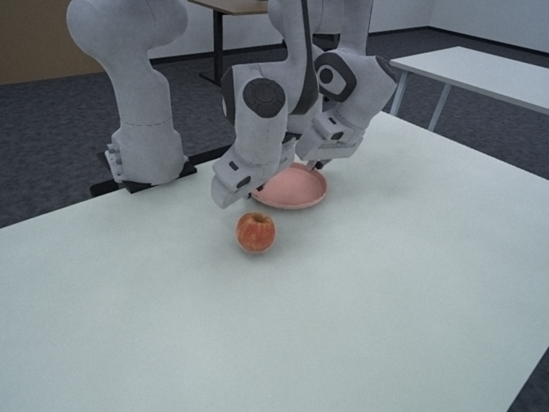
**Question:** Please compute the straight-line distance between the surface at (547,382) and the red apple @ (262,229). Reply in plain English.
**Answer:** Close to 55.2 in.

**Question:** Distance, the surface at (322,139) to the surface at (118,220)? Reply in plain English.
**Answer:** I get 18.1 in.

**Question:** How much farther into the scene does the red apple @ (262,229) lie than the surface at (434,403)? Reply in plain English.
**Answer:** Around 6.6 in deeper.

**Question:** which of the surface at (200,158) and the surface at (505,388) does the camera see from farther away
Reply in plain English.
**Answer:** The surface at (200,158), I'd say.

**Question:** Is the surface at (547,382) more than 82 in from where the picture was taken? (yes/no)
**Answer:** no

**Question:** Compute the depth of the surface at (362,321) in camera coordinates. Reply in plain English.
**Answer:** It's 23.5 in away.

